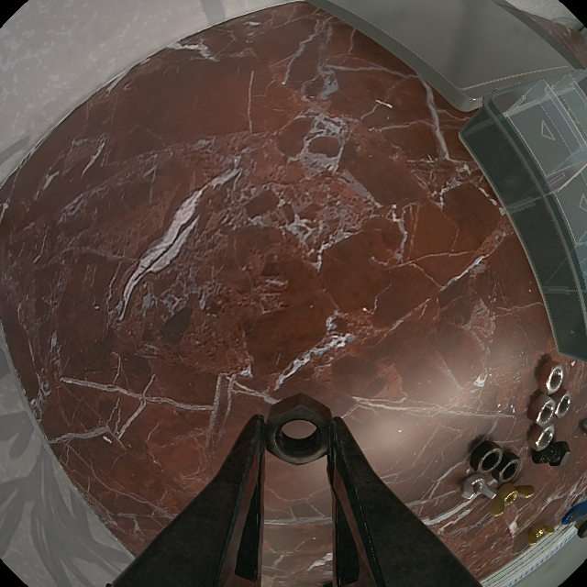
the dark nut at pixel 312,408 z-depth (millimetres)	87
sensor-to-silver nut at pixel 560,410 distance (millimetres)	139
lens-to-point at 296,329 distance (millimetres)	153
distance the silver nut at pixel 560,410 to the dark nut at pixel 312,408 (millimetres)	241
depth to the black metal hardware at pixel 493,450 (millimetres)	136
